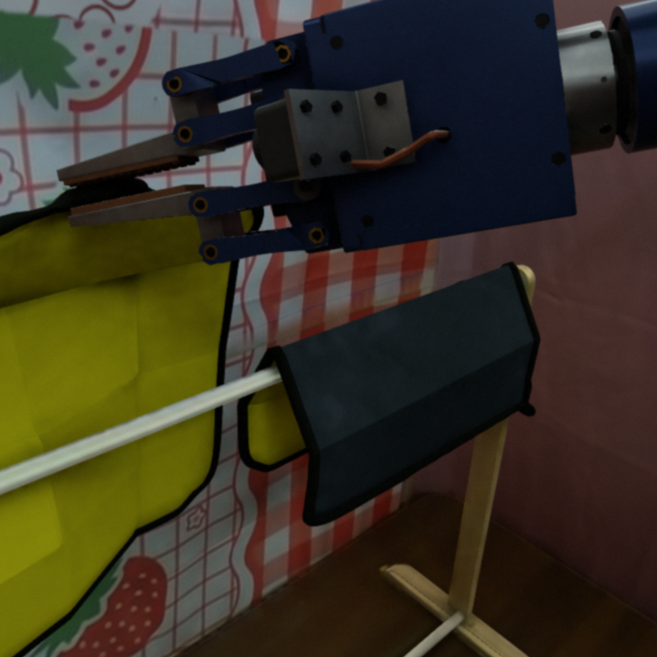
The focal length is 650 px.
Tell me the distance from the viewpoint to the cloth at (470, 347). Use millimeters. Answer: 551mm
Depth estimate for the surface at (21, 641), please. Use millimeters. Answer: 384mm
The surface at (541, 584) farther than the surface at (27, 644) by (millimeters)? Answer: 472mm
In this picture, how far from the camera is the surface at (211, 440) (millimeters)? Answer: 483mm
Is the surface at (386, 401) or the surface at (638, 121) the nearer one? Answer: the surface at (638, 121)
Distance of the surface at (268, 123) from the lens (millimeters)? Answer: 206mm
